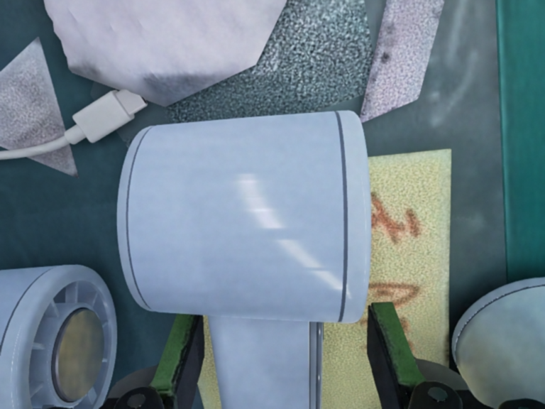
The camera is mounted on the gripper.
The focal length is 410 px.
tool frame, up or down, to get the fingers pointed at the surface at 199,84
up
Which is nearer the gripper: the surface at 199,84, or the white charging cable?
the surface at 199,84
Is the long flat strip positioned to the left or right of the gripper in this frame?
right
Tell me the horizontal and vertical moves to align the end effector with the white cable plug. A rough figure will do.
6 cm to the left; 8 cm up
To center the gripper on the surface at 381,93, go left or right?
right
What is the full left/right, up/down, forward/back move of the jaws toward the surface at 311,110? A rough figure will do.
1 cm to the right; 8 cm up; 1 cm forward
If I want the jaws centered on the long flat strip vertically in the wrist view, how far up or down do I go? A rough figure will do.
10 cm up
